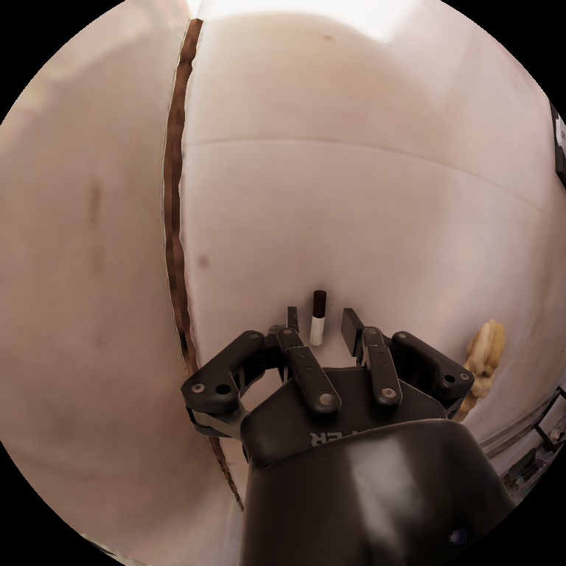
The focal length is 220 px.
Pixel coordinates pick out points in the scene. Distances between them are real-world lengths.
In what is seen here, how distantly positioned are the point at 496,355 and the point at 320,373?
176mm

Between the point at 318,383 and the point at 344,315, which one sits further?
the point at 344,315

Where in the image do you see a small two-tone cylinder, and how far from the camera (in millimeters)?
(315, 327), 170 millimeters

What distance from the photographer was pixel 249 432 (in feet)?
0.204

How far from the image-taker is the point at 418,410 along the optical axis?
66 millimetres

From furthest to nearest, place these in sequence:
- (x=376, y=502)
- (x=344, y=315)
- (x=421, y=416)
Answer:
1. (x=344, y=315)
2. (x=421, y=416)
3. (x=376, y=502)

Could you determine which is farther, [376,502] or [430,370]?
[430,370]

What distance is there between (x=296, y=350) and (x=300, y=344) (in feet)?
0.040

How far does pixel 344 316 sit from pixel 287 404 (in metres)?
0.101

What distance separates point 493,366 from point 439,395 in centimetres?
12.7

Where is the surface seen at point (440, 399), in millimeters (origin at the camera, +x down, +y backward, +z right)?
(54, -76, 73)

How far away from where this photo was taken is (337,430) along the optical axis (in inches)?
2.46

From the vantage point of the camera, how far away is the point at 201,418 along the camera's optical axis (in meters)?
0.075

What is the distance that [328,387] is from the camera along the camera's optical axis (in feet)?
0.249

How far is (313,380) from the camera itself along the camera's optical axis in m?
0.079

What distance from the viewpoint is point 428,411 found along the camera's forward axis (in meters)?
0.064

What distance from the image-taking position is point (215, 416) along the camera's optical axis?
73 mm

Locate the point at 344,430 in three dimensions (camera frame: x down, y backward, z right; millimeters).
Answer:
(50, -62, 21)
